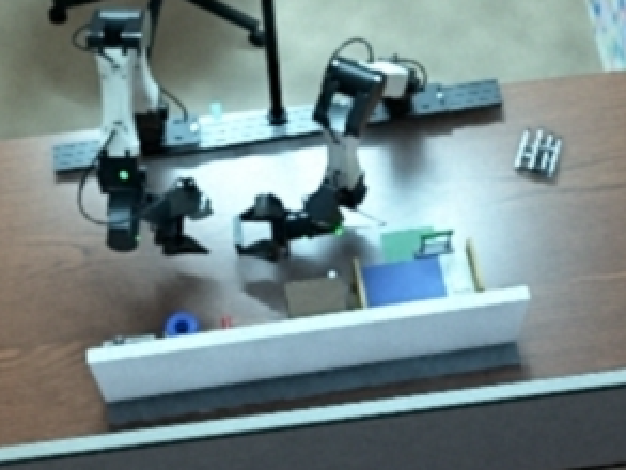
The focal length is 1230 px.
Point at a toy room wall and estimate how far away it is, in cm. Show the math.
Pixel: (257, 374)
Edges: (92, 368), (527, 303)
Span in pixels = sqrt((527 - 92)^2 + (368 - 303)^2) = 440 px
Actual span: about 76.8 cm
Distance = focal length * actual span / span in pixels = 1230 * 76.8 / 440 = 214.7 cm
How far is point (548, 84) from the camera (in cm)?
257.3
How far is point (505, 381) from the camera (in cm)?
228.6
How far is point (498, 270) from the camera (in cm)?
238.6
